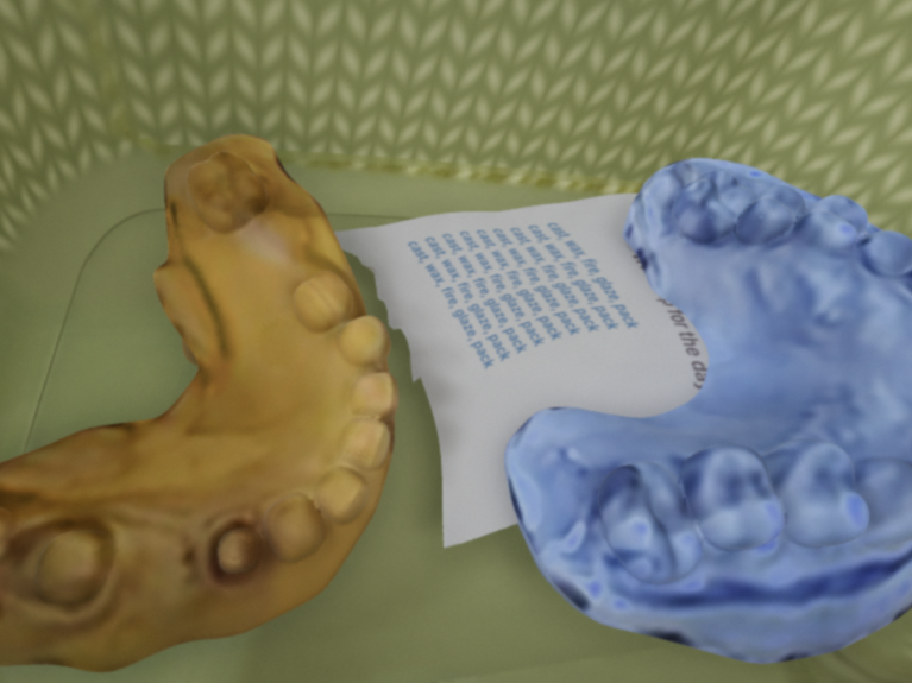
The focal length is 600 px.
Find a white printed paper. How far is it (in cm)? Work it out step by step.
Position in the image: (570, 269)
Opposite edges: (413, 382), (659, 297)
Span in pixels = √((659 − 413)² + (382 − 297)²) = 260 px
Physical span ≈ 4.2 cm
Distance from the camera = focal length × physical span / span in pixels = 600 × 4.2 / 260 = 9.7 cm
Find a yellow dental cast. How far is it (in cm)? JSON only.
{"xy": [80, 546], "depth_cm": 6.3}
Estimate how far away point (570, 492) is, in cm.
7.3
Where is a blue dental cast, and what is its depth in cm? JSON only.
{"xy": [762, 520], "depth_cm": 5.7}
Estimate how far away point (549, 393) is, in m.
0.09
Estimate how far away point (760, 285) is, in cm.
8.8
